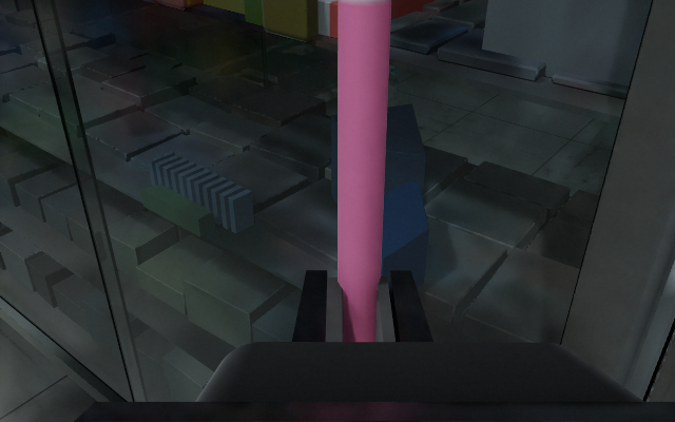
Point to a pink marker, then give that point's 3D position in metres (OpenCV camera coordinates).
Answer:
(362, 99), at (0.004, -0.018, 0.098)

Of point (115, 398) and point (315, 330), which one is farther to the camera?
point (115, 398)

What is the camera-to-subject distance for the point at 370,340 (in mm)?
121

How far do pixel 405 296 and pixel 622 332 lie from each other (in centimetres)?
32.5

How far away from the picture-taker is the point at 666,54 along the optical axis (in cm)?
30.5

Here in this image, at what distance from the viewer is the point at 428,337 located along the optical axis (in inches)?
4.04

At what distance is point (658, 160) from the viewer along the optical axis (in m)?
0.329

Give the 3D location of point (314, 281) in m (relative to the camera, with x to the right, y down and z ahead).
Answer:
(-0.004, 0.013, 0.118)

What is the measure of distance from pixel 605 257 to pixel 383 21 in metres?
0.323

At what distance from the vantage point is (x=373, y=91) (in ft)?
0.322

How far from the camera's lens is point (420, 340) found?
4.01 inches

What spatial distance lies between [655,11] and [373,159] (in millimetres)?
261

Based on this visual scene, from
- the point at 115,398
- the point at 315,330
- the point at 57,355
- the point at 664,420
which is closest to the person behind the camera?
the point at 664,420

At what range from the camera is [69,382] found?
1317 mm

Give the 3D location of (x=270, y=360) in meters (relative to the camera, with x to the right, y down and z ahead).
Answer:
(-0.004, 0.008, 0.036)

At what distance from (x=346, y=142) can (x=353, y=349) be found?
68mm

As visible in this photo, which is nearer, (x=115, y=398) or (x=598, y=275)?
(x=598, y=275)

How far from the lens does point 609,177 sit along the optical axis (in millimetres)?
350
